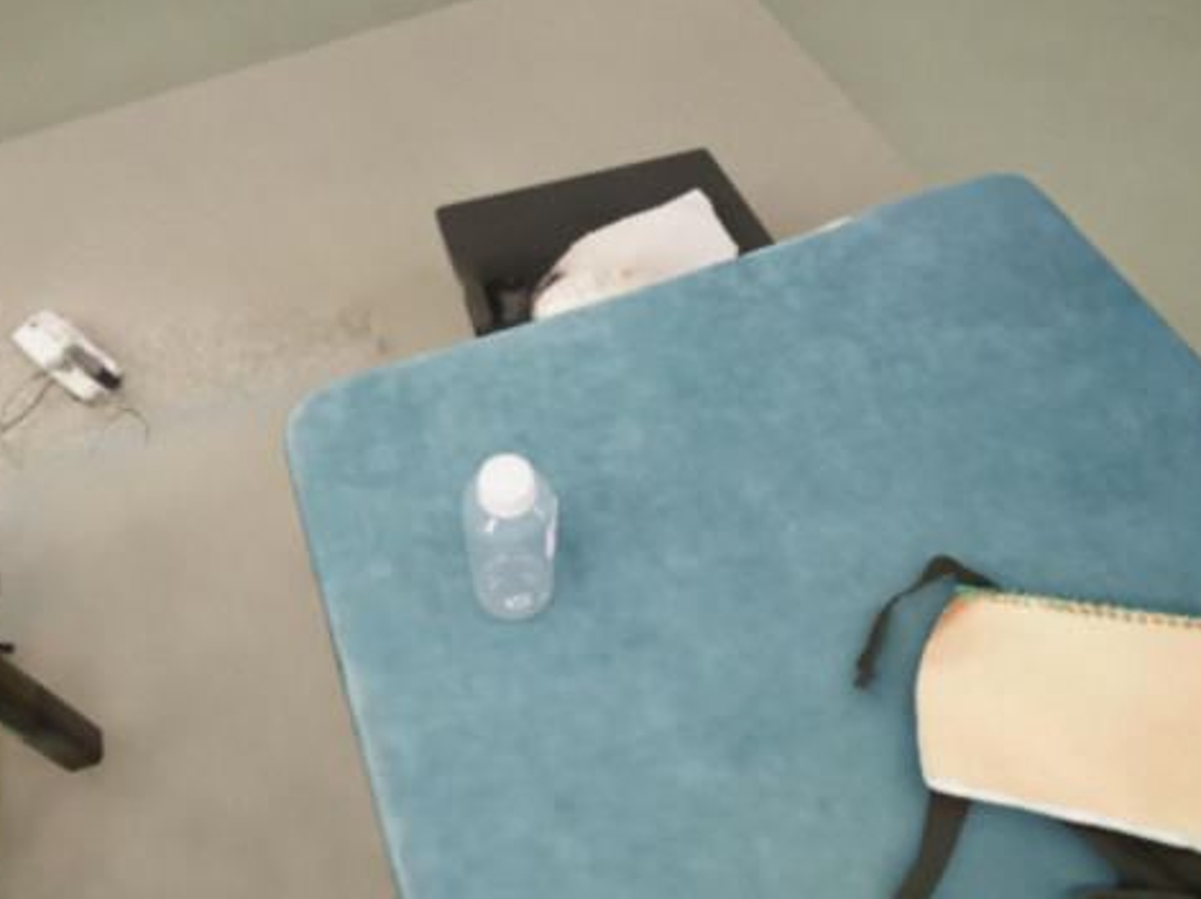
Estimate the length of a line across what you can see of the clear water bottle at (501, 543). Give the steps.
True size ≈ 5.6 cm
Edges: (465, 543), (553, 543)
Apparent size = 553 - 465 = 88 px
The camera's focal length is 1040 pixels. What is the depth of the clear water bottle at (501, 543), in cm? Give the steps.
Depth = focal length × true size / apparent size = 1040 × 5.6 / 88 = 66.2 cm
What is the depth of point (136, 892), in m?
1.427
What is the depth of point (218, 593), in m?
1.672
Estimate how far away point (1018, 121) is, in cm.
208.2
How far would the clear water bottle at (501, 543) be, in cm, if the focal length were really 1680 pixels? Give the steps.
Depth = focal length × true size / apparent size = 1680 × 5.6 / 88 = 106.9 cm
